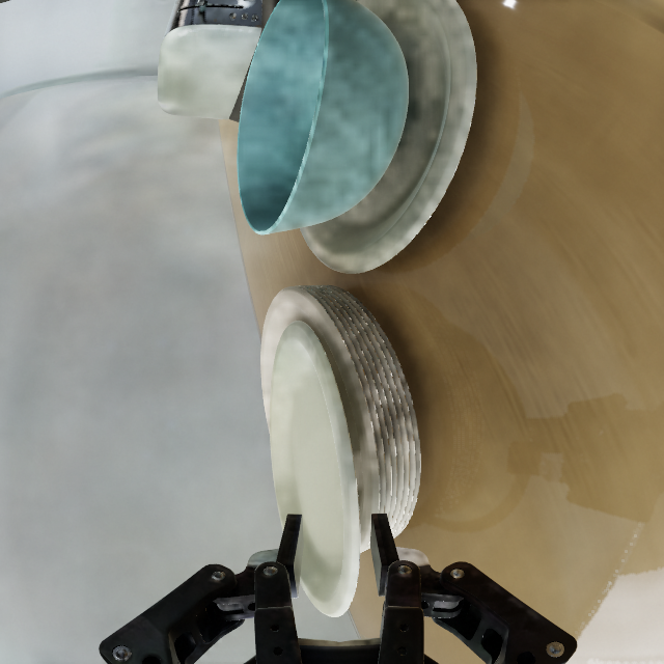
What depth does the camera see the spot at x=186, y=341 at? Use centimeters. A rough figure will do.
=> 51cm
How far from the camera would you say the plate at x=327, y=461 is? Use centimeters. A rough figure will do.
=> 20cm
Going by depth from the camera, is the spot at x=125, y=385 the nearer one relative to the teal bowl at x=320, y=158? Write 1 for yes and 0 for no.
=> 0
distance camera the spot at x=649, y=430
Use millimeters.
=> 70mm
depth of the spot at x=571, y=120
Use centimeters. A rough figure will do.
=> 8cm
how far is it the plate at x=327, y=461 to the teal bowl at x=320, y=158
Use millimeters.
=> 179mm
